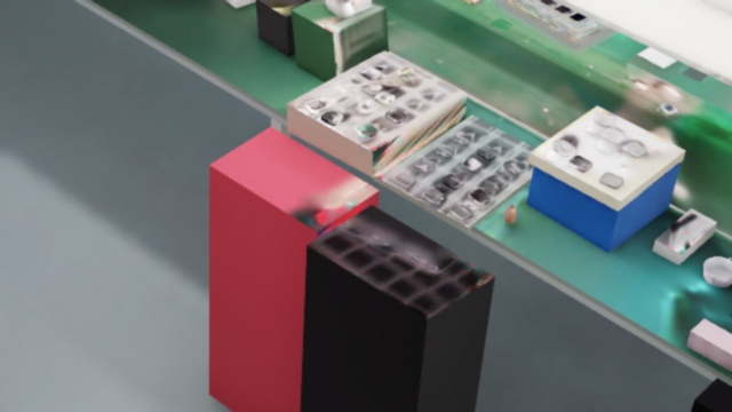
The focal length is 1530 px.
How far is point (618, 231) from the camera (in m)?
3.150
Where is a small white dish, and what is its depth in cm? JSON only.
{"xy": [719, 278], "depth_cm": 309.2}
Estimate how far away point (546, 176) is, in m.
3.199
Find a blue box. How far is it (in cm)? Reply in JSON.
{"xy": [651, 177], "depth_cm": 314.3}
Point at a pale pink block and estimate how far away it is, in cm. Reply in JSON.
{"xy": [699, 337], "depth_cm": 293.2}
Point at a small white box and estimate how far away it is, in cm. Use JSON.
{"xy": [699, 229], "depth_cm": 319.8}
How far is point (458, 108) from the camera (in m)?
3.471
